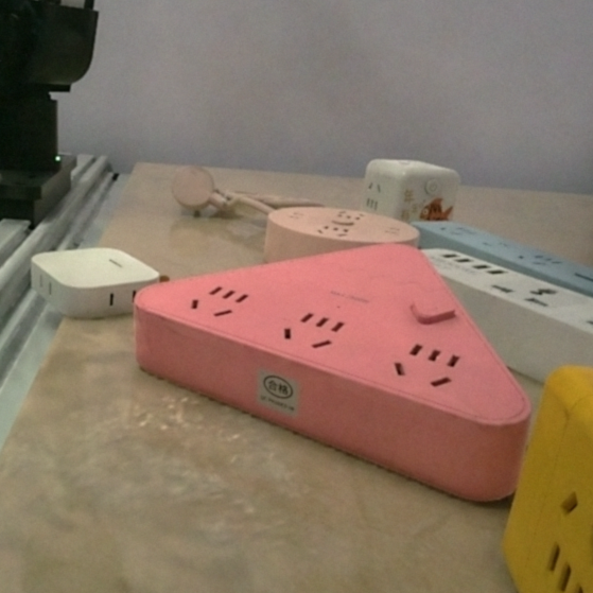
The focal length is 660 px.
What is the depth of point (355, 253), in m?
0.303
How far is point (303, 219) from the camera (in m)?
0.447
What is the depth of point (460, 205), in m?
0.728
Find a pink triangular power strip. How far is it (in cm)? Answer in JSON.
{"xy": [282, 329], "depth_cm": 24.3}
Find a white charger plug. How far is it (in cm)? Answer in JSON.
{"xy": [76, 272], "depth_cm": 34.0}
